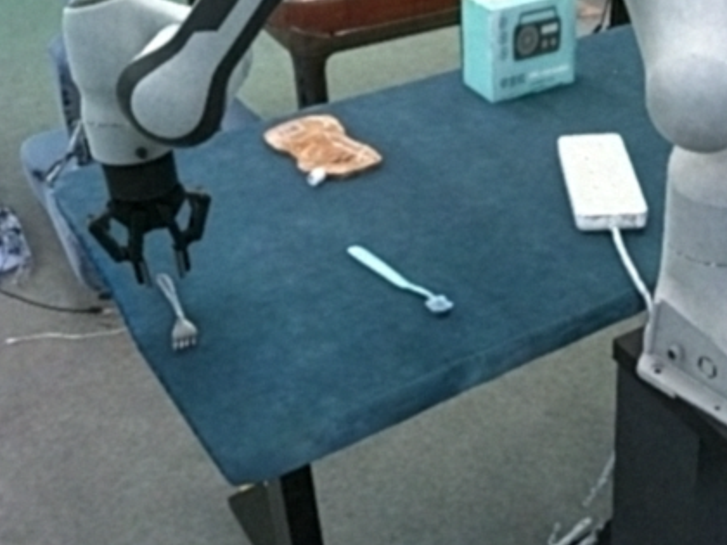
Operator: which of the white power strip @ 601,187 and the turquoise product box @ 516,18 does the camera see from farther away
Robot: The turquoise product box
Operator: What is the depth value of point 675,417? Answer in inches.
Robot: 40.1 in
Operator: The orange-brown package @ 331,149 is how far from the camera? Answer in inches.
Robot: 59.8 in
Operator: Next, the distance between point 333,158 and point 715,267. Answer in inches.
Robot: 28.1 in
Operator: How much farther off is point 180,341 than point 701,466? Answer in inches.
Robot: 6.6 in
